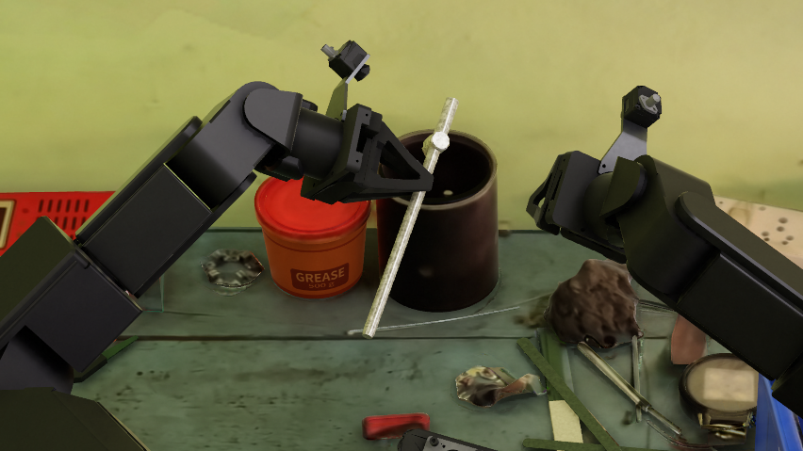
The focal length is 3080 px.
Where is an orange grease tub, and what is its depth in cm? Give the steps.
Position in the image: (291, 269)
Endpoints: (269, 264), (363, 258)
Size in pixels = √((363 - 269)² + (264 - 258)²) = 94 px
Real size ≈ 9.6 cm
Depth = focal length · real size / size in pixels = 3080 · 9.6 / 94 = 314.6 cm
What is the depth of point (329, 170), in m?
2.743
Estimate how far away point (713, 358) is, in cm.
299.5
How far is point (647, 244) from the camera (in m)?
2.444
